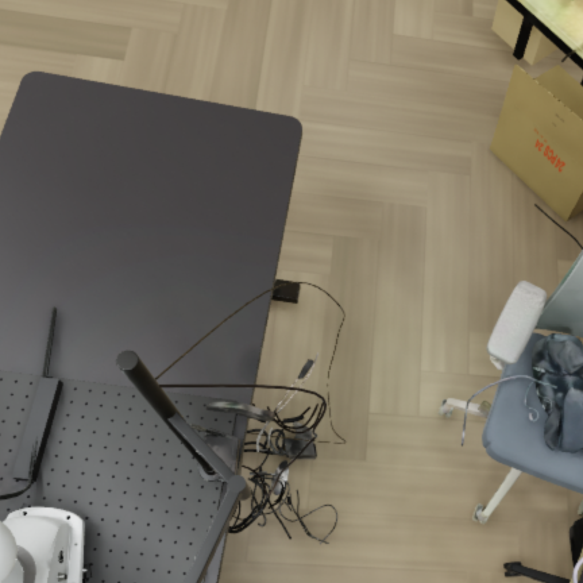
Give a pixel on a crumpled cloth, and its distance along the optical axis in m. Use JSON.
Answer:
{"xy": [580, 414], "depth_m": 1.486}

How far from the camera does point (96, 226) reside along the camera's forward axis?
1660mm

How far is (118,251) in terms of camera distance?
1.621m

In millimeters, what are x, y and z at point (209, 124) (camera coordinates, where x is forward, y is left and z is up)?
(1803, 177, 393)

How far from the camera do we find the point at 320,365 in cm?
228.9

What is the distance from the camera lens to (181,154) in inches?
69.20

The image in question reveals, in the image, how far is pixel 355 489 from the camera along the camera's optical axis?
203.5 cm

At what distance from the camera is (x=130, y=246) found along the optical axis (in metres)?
1.627

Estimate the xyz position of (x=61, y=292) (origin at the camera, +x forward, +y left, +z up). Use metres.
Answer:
(1.573, 0.492, -0.030)

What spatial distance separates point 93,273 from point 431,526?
1.263 metres

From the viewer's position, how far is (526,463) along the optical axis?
156.2 centimetres

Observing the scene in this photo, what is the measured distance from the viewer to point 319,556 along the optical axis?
6.321 feet
